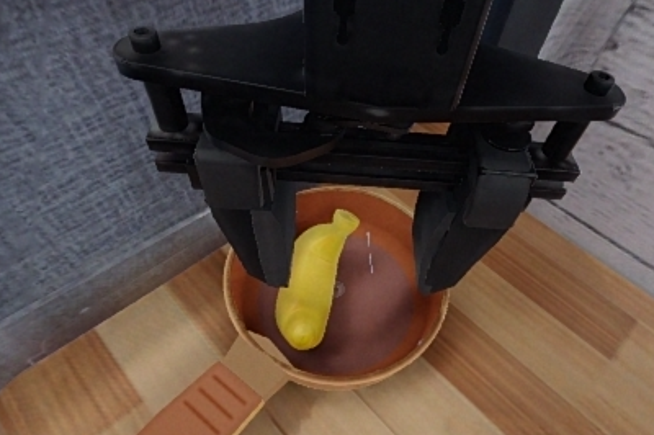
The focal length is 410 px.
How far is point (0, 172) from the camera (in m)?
0.142
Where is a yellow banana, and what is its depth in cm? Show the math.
Position in the image: (300, 303)
Edges: (291, 344), (329, 224)
Apparent size = sqrt((329 - 291)^2 + (344 - 224)^2) = 126 px
True size: about 5.0 cm
Depth = focal length * true size / apparent size = 410 * 5.0 / 126 = 16.3 cm
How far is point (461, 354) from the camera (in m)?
0.174
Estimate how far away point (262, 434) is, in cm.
14.9
